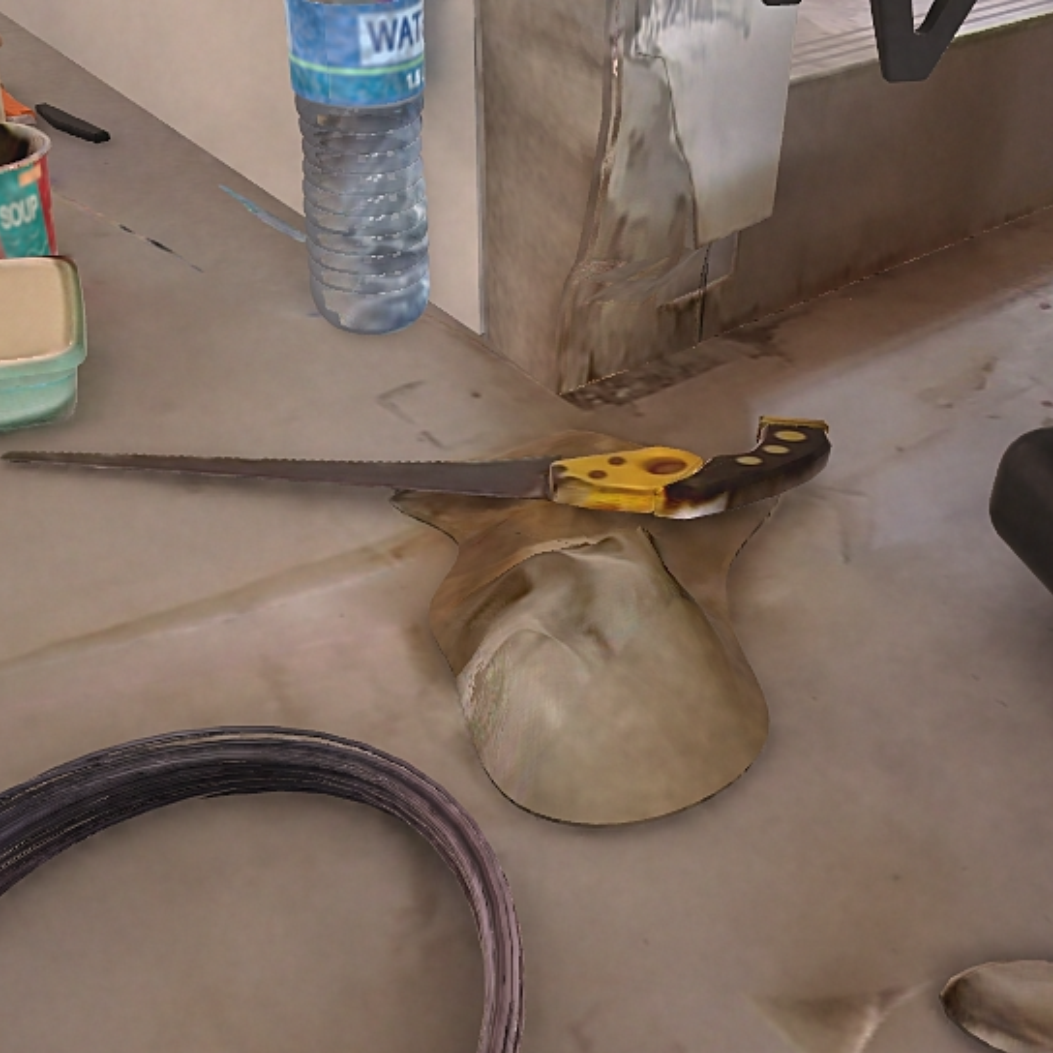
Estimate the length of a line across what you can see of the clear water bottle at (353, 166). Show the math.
True size ≈ 8.3 cm
Edge pixels: (302, 168), (423, 164)
Size in pixels = √((423 − 302)² + (168 − 164)²) = 121 px
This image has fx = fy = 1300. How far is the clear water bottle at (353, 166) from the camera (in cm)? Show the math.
Depth = focal length × true size ÷ size in pixels = 1300 × 8.3 ÷ 121 = 89.2 cm
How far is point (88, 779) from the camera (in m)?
0.552
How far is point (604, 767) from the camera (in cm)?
58.9
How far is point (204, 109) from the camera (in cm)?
119.8
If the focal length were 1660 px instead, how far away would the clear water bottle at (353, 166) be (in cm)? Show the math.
Depth = focal length × true size ÷ size in pixels = 1660 × 8.3 ÷ 121 = 113.9 cm
